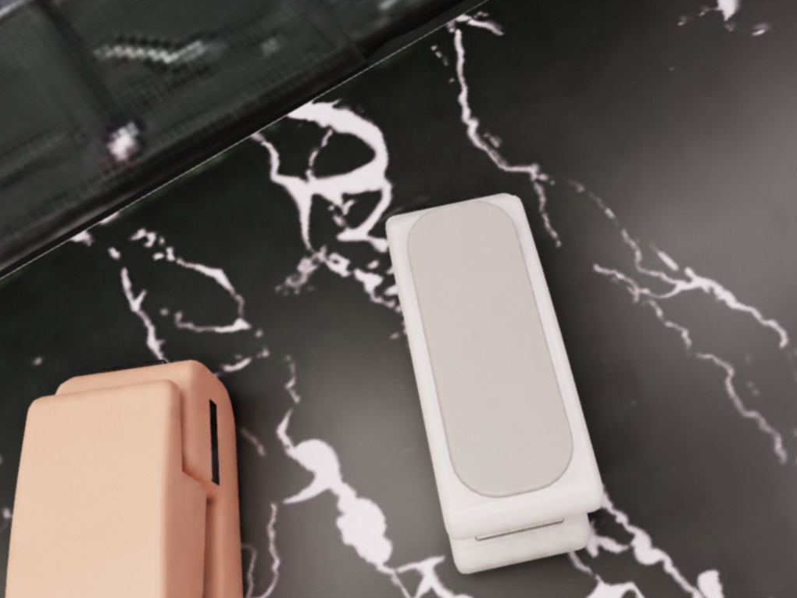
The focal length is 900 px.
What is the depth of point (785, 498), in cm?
17.2
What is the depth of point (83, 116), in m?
0.218
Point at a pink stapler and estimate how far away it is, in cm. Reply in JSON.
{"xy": [103, 487], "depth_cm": 13.7}
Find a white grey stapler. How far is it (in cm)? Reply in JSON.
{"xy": [512, 437], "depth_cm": 13.4}
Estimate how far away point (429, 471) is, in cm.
17.8
